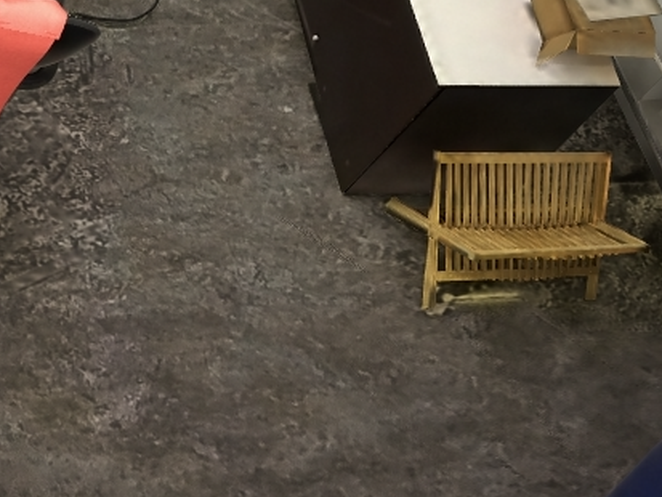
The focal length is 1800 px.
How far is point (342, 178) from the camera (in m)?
3.928
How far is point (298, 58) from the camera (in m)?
4.093
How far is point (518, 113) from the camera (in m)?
3.804
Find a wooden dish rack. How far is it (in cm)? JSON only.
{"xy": [518, 223], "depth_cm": 392.2}
